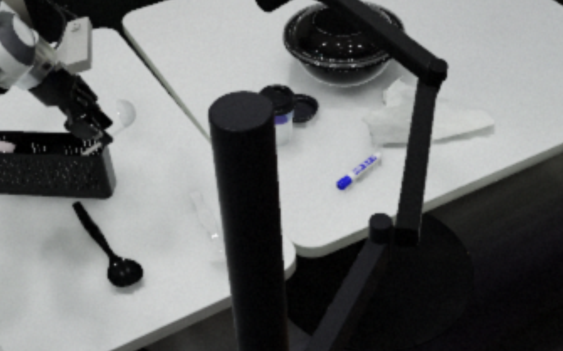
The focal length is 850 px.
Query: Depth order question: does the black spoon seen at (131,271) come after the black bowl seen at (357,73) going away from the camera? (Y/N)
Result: N
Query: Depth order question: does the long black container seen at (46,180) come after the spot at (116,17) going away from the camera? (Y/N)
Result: N
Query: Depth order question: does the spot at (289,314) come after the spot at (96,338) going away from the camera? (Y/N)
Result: Y
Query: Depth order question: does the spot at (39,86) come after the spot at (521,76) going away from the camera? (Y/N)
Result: N
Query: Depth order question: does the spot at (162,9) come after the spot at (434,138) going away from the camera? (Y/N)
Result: Y
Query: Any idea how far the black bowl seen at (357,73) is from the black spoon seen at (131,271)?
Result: 2.1 ft
